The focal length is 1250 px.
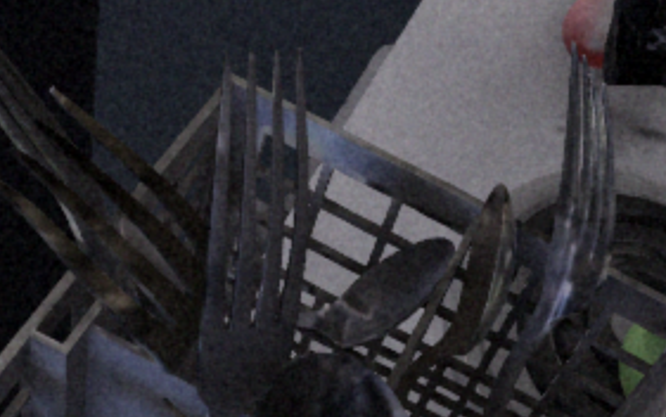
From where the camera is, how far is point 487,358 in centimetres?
31.1

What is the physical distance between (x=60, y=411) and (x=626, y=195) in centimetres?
22.8

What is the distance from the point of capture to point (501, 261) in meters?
0.25

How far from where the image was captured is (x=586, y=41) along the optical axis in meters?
0.46

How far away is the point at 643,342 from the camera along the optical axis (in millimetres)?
358

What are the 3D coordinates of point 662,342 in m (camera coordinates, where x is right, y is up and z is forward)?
(0.094, -0.038, 0.354)

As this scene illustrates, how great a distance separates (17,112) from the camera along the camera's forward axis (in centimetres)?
22.7

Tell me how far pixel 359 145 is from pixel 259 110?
0.03m

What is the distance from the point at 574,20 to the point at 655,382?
216 mm

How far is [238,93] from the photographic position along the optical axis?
0.933 ft

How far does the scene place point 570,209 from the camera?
26.4 cm

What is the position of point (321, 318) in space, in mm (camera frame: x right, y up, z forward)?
(-3, -26, 298)

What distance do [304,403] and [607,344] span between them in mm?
97

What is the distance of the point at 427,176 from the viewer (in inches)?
10.92

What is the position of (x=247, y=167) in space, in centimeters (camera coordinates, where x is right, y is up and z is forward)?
(-1.4, 0.7, 20.4)

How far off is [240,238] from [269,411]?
0.03 meters

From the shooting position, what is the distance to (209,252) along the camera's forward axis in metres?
0.21
